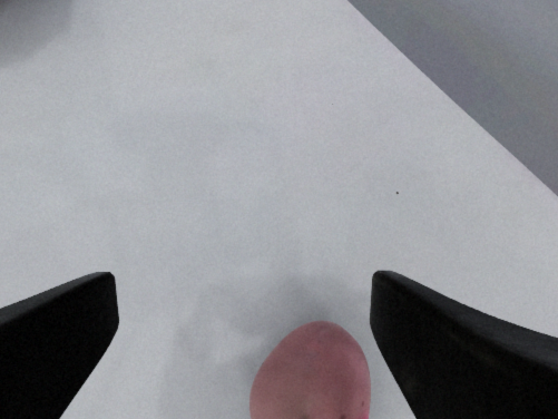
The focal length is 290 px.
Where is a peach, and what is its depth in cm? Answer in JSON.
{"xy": [325, 403], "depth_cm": 12.0}
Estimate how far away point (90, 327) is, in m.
0.083
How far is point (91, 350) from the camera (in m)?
0.084
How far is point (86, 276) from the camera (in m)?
0.089
